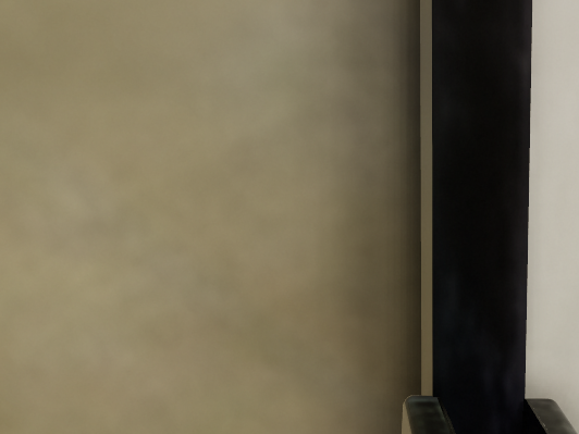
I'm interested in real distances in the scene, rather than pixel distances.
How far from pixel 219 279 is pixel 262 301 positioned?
0.037ft

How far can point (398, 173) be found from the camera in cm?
17.8

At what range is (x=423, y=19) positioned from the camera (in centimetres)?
15.8

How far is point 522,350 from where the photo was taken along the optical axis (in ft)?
0.521

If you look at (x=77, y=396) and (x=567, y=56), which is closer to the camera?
(x=567, y=56)

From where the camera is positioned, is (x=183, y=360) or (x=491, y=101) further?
(x=183, y=360)

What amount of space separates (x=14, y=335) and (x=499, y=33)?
0.125 m

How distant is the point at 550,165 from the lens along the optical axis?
0.154 metres

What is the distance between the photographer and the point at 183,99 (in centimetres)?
17.7

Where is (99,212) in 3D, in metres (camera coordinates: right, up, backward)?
(-0.042, 0.001, -0.182)

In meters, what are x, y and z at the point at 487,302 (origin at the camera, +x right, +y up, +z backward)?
(0.039, -0.017, -0.157)

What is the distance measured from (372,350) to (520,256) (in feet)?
0.150

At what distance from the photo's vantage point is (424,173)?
0.531ft

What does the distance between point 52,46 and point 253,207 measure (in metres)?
0.055

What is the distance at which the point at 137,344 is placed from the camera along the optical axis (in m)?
0.187

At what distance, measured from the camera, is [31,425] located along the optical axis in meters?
0.191

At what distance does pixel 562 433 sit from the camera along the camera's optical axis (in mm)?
143

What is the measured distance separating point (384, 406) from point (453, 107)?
0.075 metres

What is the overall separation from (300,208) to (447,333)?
0.146 ft

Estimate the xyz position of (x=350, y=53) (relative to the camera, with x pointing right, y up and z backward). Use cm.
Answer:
(1.3, 3.6, -17.4)

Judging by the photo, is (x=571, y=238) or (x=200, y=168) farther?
(x=200, y=168)
